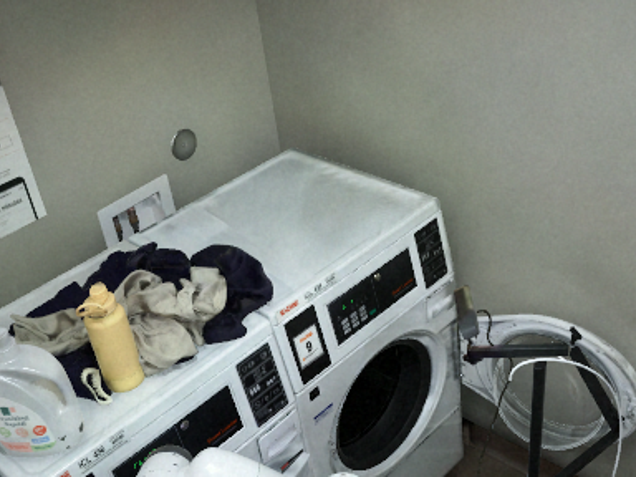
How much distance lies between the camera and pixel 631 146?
6.723ft

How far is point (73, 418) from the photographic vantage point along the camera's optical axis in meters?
1.75

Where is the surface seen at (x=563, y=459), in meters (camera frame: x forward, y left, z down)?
(2.798, -0.842, 0.757)

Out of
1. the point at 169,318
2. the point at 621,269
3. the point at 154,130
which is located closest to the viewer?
the point at 169,318

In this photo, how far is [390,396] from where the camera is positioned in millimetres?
2775

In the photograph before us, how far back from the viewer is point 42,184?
7.849 ft

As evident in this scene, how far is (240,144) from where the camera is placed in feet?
9.58

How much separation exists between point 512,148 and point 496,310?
61.2 centimetres

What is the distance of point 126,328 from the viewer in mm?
1853

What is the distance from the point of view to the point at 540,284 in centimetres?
248.6

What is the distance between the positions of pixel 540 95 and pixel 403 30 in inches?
18.34

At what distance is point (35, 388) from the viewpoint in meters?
1.70

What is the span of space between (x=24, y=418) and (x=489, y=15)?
1.49 metres

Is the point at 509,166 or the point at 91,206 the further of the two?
the point at 91,206

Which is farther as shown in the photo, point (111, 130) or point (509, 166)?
point (111, 130)

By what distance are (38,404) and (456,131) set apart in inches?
54.54

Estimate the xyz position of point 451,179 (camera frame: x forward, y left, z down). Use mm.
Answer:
(2539, -412, -182)
